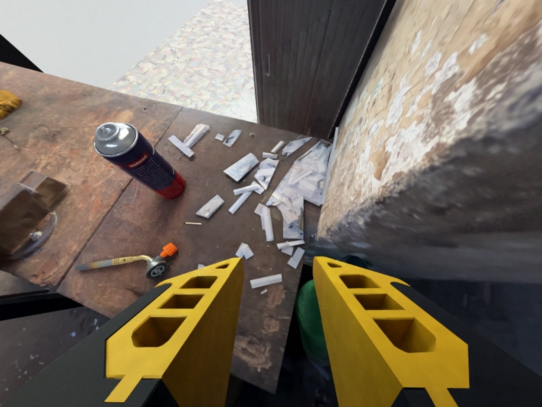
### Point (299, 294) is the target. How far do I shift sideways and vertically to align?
right by 4.6 centimeters, down by 22.1 centimeters

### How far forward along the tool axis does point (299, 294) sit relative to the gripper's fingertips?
14.8 centimeters

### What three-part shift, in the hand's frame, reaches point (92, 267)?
left by 34.9 centimeters, down by 18.5 centimeters, forward by 17.0 centimeters

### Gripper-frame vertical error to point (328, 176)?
down by 4.7 centimeters

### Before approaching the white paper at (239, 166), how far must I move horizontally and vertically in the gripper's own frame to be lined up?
left by 8.7 centimeters, down by 3.0 centimeters

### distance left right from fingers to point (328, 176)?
right by 12.1 centimeters

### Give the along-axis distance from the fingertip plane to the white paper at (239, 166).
34.2 centimeters

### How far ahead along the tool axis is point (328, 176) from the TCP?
32.1 centimeters

